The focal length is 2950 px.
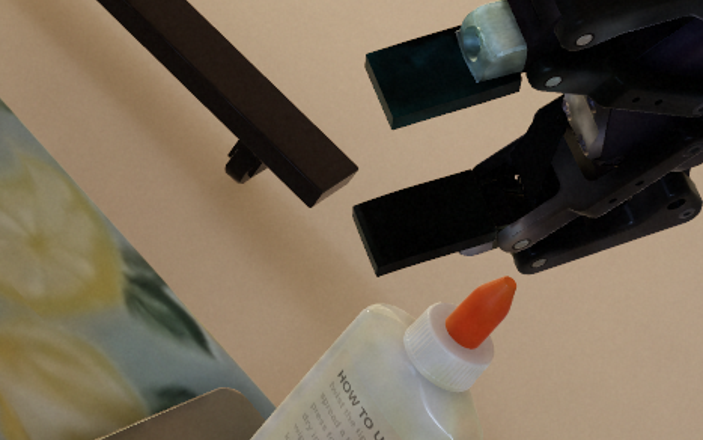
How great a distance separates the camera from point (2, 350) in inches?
40.61

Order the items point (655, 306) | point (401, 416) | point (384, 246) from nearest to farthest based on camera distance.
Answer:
1. point (384, 246)
2. point (401, 416)
3. point (655, 306)

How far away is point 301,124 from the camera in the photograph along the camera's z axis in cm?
250.2

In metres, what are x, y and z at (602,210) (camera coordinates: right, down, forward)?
(0.072, -0.003, 0.843)

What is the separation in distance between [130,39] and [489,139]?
40.3cm

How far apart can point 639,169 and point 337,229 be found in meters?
1.727

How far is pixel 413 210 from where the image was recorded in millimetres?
848

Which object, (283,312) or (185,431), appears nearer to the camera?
(185,431)

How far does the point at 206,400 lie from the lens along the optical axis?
105.0 cm

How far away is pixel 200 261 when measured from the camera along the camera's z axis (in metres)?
2.414

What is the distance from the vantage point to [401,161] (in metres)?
2.684

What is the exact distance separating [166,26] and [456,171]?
0.368 metres

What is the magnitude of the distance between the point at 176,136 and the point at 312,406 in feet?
5.064

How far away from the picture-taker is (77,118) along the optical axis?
2451mm

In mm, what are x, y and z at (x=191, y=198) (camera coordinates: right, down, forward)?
(-133, -18, 2466)

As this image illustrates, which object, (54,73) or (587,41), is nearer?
(587,41)

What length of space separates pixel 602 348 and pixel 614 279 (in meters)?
0.111

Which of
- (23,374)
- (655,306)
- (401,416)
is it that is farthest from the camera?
(655,306)

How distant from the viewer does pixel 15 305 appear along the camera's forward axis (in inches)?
41.37

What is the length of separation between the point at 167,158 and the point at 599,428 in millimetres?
448

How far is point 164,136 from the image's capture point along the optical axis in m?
2.503

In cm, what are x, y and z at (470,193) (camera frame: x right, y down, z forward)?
(3.4, -0.8, 85.1)
